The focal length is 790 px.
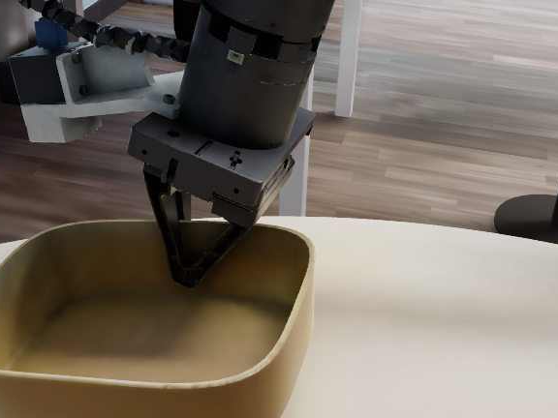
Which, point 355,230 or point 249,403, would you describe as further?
point 355,230

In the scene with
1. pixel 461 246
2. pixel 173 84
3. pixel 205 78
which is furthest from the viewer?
pixel 461 246

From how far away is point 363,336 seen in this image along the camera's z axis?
1.464 feet

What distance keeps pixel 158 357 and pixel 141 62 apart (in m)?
0.15

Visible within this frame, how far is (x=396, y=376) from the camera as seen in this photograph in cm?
41.9

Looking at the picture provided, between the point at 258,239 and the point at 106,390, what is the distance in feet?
0.39

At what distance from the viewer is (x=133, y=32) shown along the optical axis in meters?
0.38

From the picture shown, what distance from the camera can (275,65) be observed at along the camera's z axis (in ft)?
1.13

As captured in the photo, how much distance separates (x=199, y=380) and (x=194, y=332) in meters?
0.04

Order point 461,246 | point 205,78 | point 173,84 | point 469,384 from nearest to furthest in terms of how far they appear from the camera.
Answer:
1. point 205,78
2. point 173,84
3. point 469,384
4. point 461,246

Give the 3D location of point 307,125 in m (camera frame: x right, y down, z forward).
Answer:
(0.015, -0.043, 0.410)

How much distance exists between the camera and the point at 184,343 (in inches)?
16.03

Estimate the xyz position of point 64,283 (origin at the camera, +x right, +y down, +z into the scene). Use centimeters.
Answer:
(-12.1, 4.2, 44.8)

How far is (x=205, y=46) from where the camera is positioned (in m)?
0.35

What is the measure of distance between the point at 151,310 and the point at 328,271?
0.396 feet

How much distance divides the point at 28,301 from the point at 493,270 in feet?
0.93

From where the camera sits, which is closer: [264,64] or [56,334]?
[264,64]

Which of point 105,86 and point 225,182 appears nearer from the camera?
point 225,182

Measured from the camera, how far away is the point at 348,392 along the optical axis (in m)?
0.41

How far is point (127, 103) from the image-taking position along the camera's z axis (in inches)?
14.70

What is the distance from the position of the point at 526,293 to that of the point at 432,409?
125 millimetres

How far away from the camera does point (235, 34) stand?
33.9cm

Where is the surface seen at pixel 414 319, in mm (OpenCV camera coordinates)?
(79, 65, 460)
